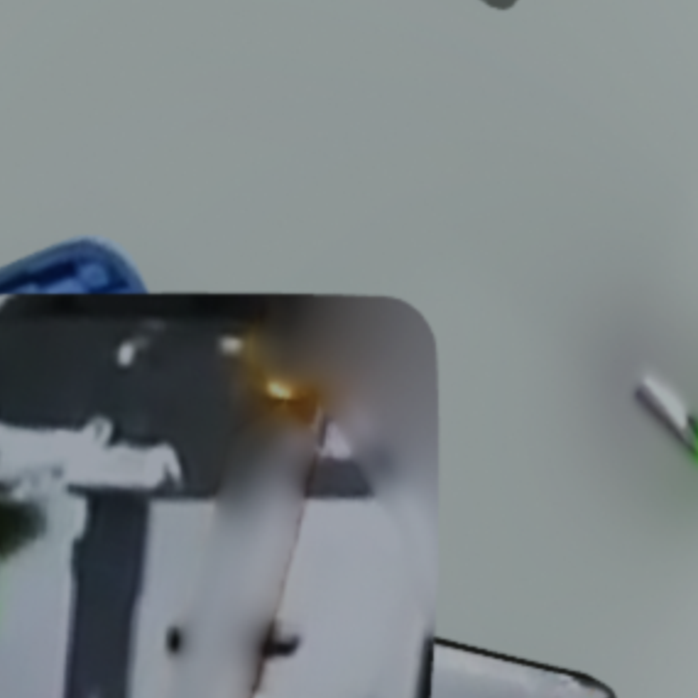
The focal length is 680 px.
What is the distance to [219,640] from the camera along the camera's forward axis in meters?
0.087

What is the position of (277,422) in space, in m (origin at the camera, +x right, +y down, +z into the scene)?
(-0.010, 0.010, 0.094)

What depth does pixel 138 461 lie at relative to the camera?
0.088 meters

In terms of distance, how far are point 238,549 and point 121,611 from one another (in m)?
0.018

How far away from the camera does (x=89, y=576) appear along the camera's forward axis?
0.276 feet

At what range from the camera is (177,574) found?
0.087 metres

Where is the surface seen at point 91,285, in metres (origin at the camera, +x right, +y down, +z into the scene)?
(-0.043, -0.011, 0.108)

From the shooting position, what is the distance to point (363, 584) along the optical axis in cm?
9.3

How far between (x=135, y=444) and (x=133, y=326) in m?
0.016

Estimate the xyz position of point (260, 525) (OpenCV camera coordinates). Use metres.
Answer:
(-0.012, 0.024, 0.091)

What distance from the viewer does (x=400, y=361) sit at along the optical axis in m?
0.099

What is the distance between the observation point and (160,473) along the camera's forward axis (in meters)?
0.089

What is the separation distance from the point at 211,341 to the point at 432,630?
2.08 inches

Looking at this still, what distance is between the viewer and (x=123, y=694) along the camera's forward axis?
0.082m

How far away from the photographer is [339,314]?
0.099 meters

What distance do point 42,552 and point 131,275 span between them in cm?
4.9

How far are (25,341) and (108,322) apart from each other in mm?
12
